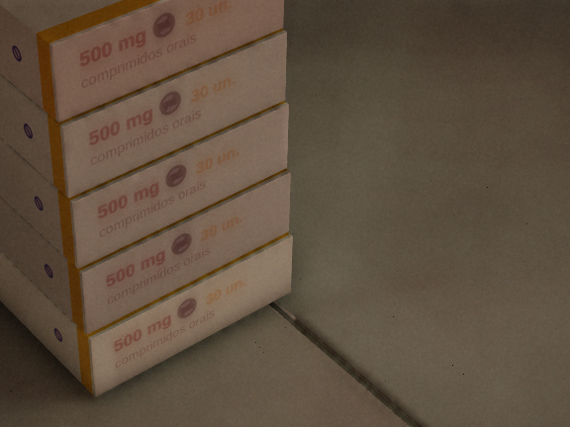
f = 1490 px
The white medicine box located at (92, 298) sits thirty-nine centimetres from the camera.
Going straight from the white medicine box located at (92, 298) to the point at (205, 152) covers five centimetres.
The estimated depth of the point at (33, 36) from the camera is thirty-five centimetres.
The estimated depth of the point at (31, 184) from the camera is thirty-eight centimetres.
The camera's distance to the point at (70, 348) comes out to forty-one centimetres.
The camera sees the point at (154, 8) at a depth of thirty-six centimetres.
